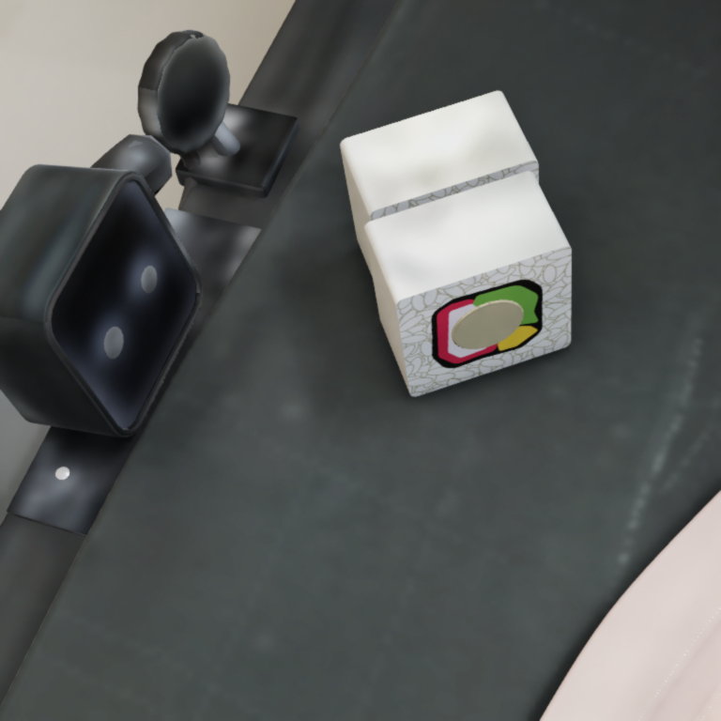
Which one is closer up, the spot at x=622, y=681 or the spot at x=352, y=376? Use a full sentence. Answer: The spot at x=622, y=681 and the spot at x=352, y=376 differ in depth, and the closer of them is the spot at x=622, y=681.
i need the depth for the spot at x=285, y=628
Measure in centimetres. Use a full sentence. Answer: The spot at x=285, y=628 is at a depth of 31.3 centimetres.
how far away is the spot at x=454, y=313 from the camera in this shot
Measure in centimetres. Use a full sentence. Answer: The spot at x=454, y=313 appears at a camera distance of 31.7 centimetres.
How far into the scene is the spot at x=414, y=532, counting from the camera, in centimetres? Use a full sentence. Answer: The spot at x=414, y=532 has a depth from the camera of 32.1 centimetres.
How far is the spot at x=285, y=628 to the spot at x=352, y=376, in centimetres? Use a full sentence. Answer: The spot at x=285, y=628 and the spot at x=352, y=376 are 6.0 centimetres apart.
What's the distance to the spot at x=290, y=504 from the camera position, in centimetres? Use a full sentence. Answer: The z-distance from the camera to the spot at x=290, y=504 is 32.8 centimetres.
What's the camera depth reading for the spot at x=45, y=617, in centimetres? Use a full sentence. Answer: The z-distance from the camera to the spot at x=45, y=617 is 31.9 centimetres.
